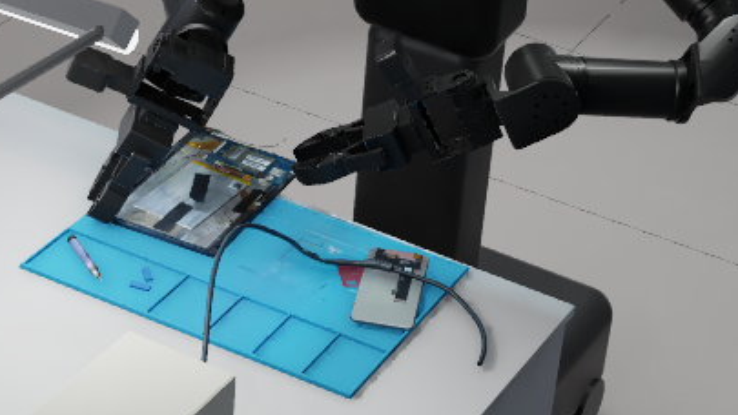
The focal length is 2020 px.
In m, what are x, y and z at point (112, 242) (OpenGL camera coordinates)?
(-0.309, -0.043, -2.451)

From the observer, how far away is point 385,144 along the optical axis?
253.3 centimetres

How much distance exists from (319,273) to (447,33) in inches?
21.85

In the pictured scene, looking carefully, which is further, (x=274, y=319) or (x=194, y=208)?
(x=194, y=208)

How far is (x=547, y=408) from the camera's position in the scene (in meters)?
2.481

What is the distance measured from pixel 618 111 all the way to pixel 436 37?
408 mm

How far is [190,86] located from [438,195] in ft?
2.306

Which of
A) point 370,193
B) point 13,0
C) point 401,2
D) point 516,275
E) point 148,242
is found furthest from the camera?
point 516,275

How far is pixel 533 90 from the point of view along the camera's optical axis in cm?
246.3

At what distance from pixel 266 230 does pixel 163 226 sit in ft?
0.554

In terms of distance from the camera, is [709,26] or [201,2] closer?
[201,2]

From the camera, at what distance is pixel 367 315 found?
7.714ft

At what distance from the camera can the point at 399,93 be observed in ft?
9.664

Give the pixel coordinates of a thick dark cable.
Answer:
(263, 228)

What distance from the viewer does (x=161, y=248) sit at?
244.9 centimetres

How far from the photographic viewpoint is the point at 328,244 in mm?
2483

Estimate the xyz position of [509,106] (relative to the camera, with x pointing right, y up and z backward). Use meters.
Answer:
(0.172, 0.124, -2.469)

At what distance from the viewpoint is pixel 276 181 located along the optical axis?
8.446 feet
